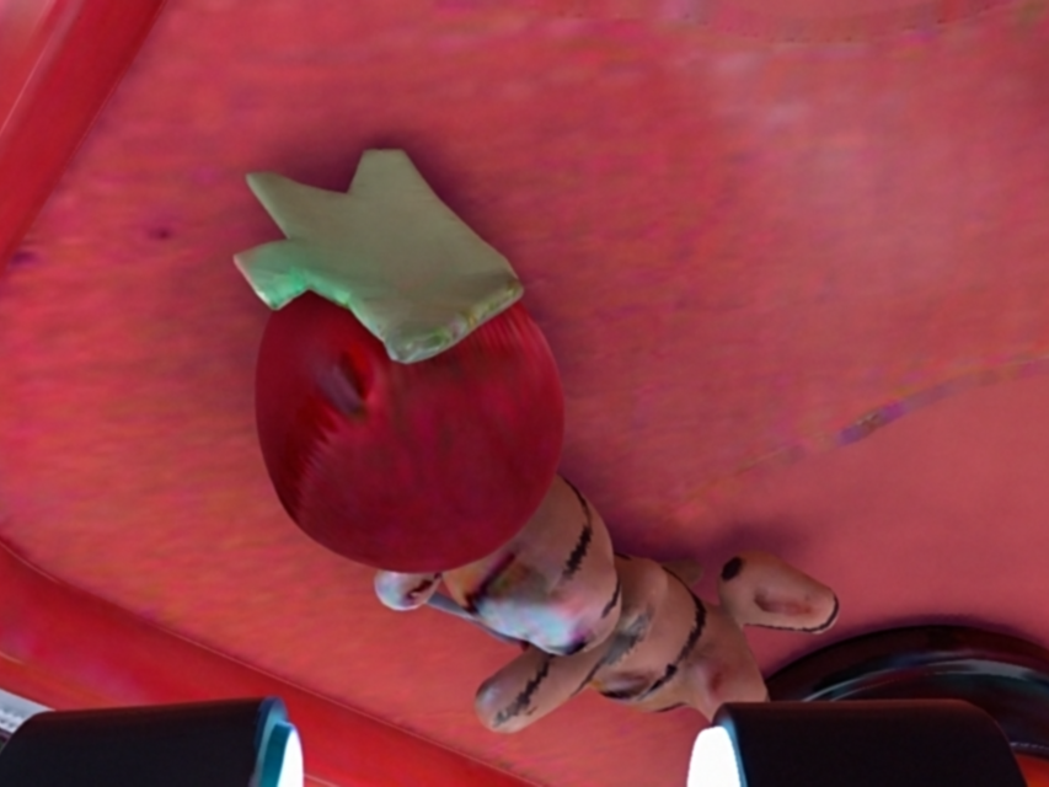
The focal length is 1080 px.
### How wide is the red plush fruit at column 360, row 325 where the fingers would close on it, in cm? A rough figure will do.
~4 cm

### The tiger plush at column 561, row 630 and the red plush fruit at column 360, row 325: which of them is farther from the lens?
The tiger plush

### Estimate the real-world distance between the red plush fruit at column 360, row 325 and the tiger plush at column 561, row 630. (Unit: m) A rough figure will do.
~0.07 m

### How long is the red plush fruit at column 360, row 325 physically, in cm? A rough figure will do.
~6 cm

